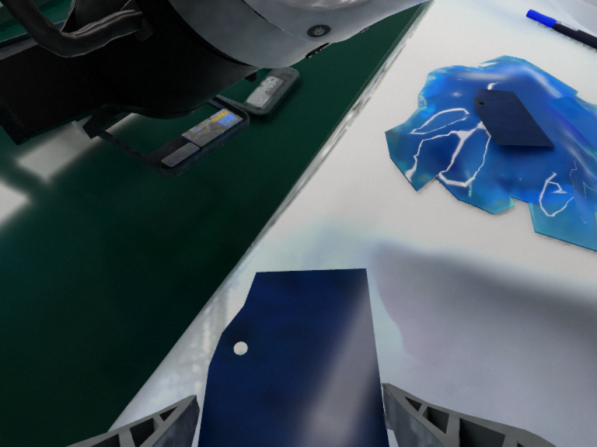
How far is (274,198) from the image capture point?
0.32m

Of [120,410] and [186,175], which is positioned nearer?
[120,410]

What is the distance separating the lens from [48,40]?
13.7 cm

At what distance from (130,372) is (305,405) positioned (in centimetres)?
14.7

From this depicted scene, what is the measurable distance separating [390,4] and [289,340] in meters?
0.09

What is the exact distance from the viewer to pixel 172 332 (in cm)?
25.1

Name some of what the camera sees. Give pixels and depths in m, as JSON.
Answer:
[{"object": "marker pen", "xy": [546, 21], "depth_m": 0.509}]

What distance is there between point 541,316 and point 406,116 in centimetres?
17.8

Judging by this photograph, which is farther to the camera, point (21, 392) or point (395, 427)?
point (21, 392)

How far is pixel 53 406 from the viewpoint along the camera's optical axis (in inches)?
8.64

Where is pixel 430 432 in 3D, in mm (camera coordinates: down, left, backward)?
(35, -22, -80)

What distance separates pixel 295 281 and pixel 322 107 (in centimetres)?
28.5

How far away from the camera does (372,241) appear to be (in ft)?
0.93

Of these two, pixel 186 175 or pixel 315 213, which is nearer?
pixel 315 213

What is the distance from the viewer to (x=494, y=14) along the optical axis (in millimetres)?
513

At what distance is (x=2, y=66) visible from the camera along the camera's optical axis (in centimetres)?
16.5

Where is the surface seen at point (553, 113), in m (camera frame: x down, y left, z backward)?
(-0.086, -0.200, -0.374)

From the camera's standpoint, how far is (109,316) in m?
0.25
